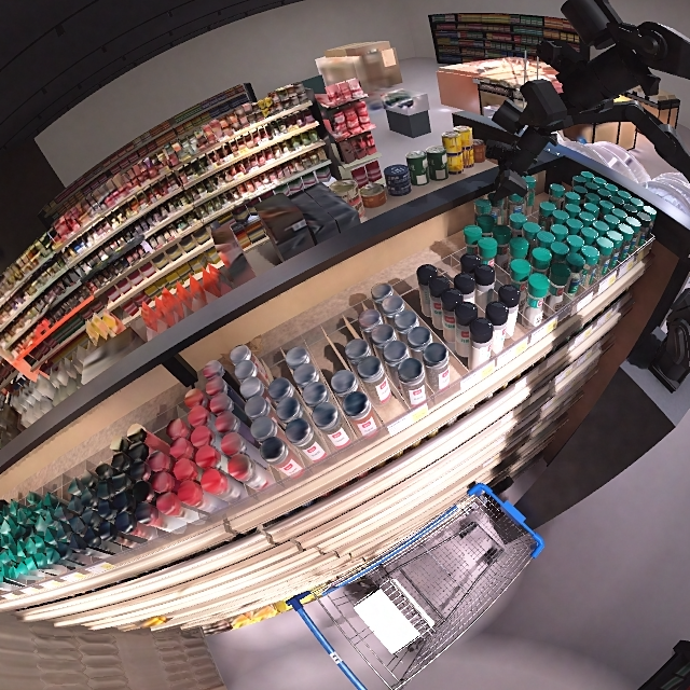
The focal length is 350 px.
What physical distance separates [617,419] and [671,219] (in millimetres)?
559

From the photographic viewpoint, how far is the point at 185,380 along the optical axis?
77.0cm

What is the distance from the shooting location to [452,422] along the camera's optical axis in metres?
0.732

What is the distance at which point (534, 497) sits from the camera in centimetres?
100.8

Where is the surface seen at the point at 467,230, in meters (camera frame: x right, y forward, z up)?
(0.259, 0.688, 0.243)

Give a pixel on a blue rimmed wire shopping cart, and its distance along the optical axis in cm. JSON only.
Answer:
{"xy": [390, 625], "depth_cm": 104.4}

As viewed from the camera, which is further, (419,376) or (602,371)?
(602,371)

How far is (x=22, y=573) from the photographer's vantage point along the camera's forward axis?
44.4cm

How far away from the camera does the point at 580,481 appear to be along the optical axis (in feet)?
2.246

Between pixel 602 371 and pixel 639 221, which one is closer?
pixel 639 221

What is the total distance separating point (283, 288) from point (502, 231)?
0.479 meters

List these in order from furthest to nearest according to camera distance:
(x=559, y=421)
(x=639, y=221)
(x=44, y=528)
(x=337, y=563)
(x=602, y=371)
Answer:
(x=559, y=421) > (x=337, y=563) > (x=602, y=371) > (x=639, y=221) > (x=44, y=528)

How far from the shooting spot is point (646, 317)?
0.806 metres

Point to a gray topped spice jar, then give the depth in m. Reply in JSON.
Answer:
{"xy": [366, 368], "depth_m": 0.558}

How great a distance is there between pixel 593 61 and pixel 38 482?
1526mm

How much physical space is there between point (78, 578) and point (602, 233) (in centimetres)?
141.4

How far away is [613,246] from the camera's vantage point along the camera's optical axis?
0.581 m

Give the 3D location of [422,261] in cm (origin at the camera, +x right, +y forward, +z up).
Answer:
(19.1, 84.1, 20.7)

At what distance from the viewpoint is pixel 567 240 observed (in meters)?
0.603
